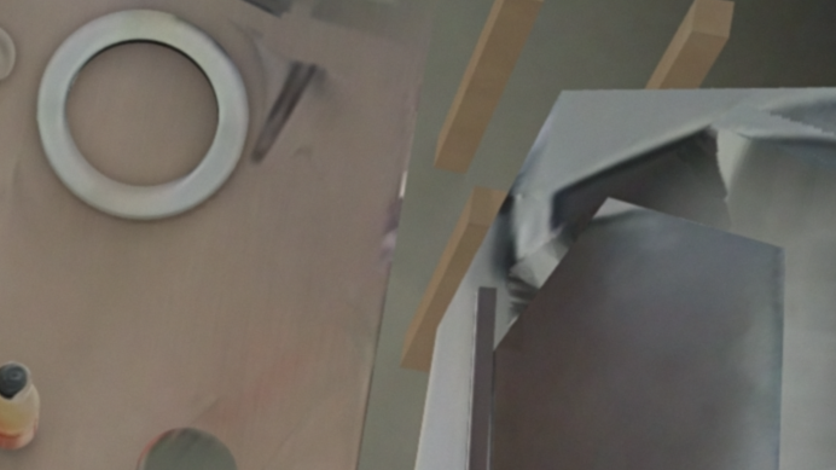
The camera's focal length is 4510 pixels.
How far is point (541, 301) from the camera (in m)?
4.636
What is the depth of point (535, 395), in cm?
463.0
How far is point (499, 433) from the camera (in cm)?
462.5
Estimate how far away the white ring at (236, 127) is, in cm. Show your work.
Real size ≈ 21.5 cm
Opposite edges: (37, 114), (248, 114)
Size in the image = 248 - 37 = 211 px
Depth = focal length · real size / size in the image = 4510 · 21.5 / 211 = 459.5 cm
